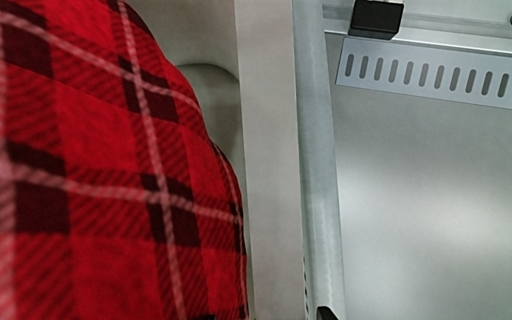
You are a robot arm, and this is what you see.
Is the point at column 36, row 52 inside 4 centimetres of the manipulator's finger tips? No
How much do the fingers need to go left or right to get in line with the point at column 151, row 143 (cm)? 3.3 centimetres left
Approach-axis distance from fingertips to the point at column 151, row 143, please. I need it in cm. Around 2.5 centimetres
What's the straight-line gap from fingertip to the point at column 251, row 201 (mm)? Around 36 millimetres
